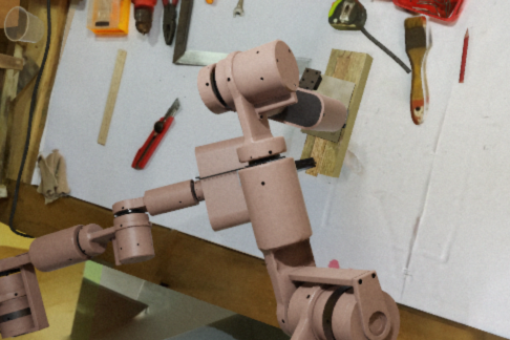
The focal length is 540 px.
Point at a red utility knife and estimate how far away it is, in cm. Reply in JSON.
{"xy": [157, 137], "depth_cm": 112.0}
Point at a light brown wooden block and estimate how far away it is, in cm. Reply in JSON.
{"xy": [358, 64], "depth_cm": 92.5}
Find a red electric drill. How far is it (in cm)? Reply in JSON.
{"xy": [143, 9], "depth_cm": 110.5}
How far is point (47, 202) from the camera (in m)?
1.232
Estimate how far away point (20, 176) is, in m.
1.266
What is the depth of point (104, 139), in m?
1.192
